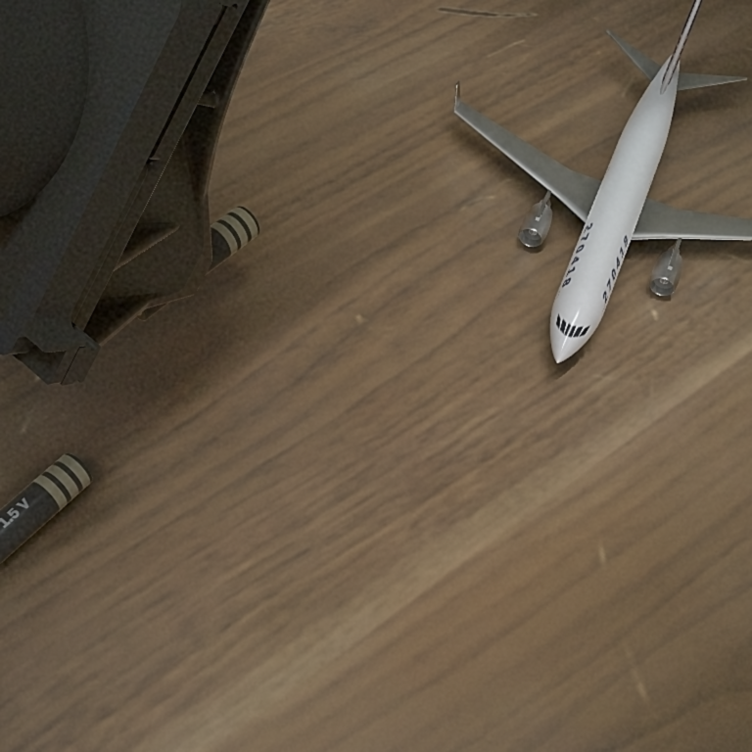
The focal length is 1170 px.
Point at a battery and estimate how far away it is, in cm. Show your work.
Pixel: (42, 492)
Endpoints: (21, 491), (48, 520)
Apparent size = sqrt((48 - 21)^2 + (520 - 491)^2) = 40 px
True size: about 1.0 cm
Depth = focal length * true size / apparent size = 1170 * 1.0 / 40 = 29.2 cm
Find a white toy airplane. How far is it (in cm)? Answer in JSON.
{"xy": [625, 197], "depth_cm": 36.0}
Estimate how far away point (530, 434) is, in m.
0.335
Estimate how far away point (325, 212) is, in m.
0.375
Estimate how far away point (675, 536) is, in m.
0.320
